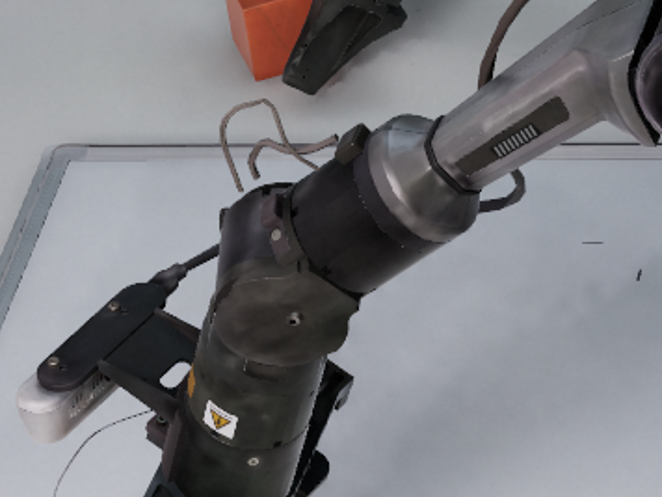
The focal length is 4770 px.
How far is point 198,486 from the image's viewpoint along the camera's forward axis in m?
2.144

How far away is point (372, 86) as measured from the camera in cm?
269.1

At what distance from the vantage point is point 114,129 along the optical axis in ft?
8.832

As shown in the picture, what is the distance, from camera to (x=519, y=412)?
2396 millimetres

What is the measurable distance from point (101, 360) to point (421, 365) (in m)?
0.327

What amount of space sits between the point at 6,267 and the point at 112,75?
0.205m

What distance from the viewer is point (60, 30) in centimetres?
278.5

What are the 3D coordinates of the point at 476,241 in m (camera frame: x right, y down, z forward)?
(0.077, -0.004, 2.523)

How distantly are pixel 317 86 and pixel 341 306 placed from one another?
659 millimetres

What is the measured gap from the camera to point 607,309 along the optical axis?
245.5 cm

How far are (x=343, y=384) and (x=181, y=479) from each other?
0.104 metres

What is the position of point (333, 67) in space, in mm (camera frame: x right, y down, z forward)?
(2, -101, 2676)

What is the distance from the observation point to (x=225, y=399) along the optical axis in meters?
2.093

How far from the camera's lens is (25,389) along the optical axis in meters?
2.147

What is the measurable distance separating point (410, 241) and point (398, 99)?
26.85 inches

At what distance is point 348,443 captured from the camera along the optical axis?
2396mm

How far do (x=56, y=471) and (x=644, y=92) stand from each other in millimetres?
612

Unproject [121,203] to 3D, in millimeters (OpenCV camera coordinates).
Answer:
(-114, -24, 2605)
